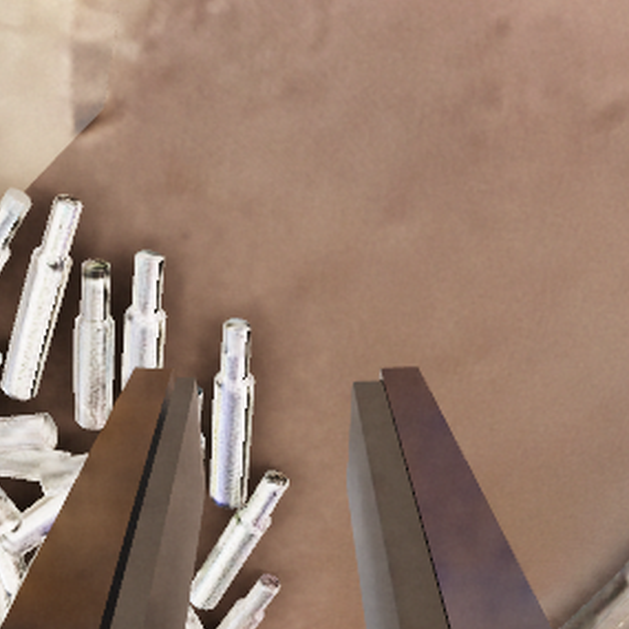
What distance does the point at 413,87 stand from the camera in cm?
13.7

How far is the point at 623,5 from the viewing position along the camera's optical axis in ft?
0.429

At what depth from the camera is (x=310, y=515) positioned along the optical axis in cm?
18.0

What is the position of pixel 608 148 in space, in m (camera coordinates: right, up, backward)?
(0.067, 0.035, -0.144)

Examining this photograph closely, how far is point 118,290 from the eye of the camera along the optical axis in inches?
5.99

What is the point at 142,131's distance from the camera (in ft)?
0.452

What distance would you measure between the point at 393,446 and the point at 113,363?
0.372 feet

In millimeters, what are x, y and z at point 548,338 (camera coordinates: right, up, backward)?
(57, -7, -162)

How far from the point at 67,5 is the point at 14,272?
0.062m

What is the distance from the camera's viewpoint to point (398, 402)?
0.216ft

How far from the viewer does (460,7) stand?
13.0 cm

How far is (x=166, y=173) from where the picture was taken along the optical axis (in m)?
0.142

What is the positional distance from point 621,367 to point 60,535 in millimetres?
155

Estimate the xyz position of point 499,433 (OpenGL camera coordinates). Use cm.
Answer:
(4.7, -3.2, -17.2)

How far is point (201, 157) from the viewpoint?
14.1 cm

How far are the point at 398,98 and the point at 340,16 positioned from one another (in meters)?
0.021

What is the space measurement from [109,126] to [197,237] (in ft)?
0.101
